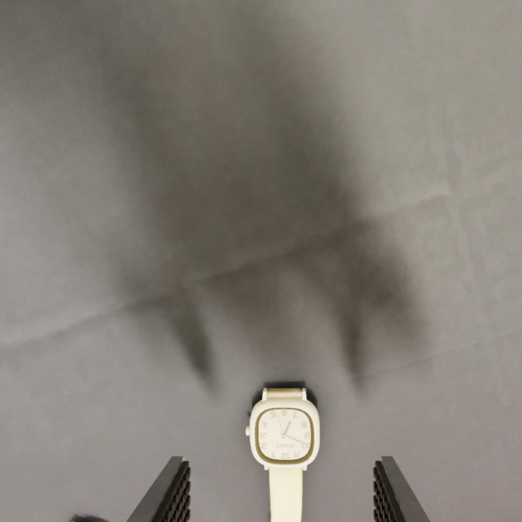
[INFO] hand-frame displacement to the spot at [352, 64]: right 3 centimeters / up 16 centimeters / forward 1 centimeter
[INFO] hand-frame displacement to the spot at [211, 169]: left 3 centimeters / up 12 centimeters / forward 2 centimeters
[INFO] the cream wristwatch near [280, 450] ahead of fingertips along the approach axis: 5 centimeters
